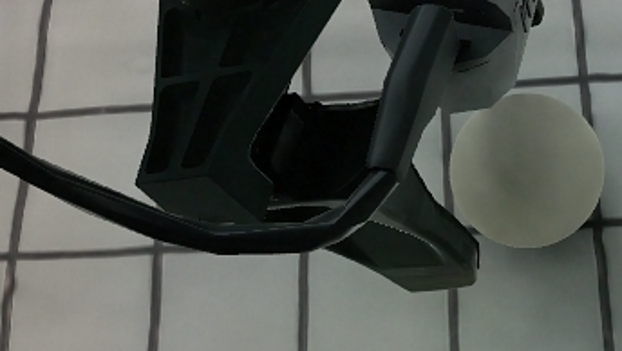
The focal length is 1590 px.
the depth at the white table tennis ball near (527, 160) (cm)? Leave out the unit.
Answer:
38.9
how far the surface at (335, 178) from the white table tennis ball near (527, 160)
Use cm. Leave out the unit.
Answer:
8.5
Camera-to-surface at (237, 214) range (cm)? Leave out the unit.
Answer:
31.5
In terms of depth, which comes first from the camera: the surface at (42, 89) or the surface at (386, 227)?
Answer:
surface at (386, 227)
If I'm looking through this camera, how far away is the surface at (335, 178) (cm)? Leave out the unit.
Answer:
31.9
